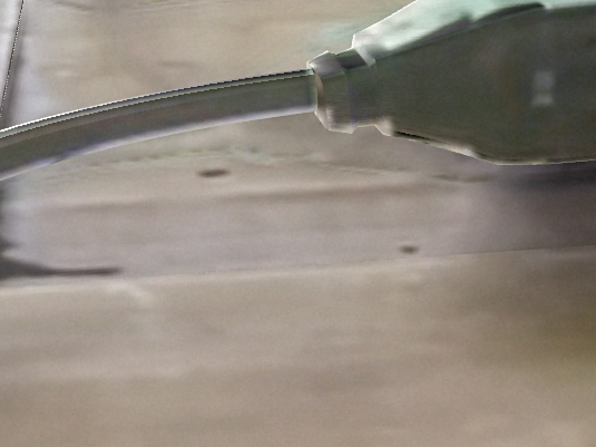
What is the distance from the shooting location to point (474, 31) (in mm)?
355

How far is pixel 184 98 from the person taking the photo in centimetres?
35.4

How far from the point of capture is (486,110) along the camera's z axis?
360 millimetres

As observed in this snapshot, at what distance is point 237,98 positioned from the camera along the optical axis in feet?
1.162

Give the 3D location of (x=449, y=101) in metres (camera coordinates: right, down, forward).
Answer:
(0.022, -0.017, 0.359)

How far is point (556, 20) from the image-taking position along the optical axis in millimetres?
357

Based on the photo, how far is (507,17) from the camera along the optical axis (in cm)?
35.6

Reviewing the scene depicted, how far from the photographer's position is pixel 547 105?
362 millimetres

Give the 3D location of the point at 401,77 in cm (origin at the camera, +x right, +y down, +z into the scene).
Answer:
(1.5, -2.1, 35.6)

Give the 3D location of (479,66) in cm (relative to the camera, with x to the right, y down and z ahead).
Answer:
(2.6, -2.2, 35.7)

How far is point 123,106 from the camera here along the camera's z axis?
1.161 feet

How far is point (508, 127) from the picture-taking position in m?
0.362
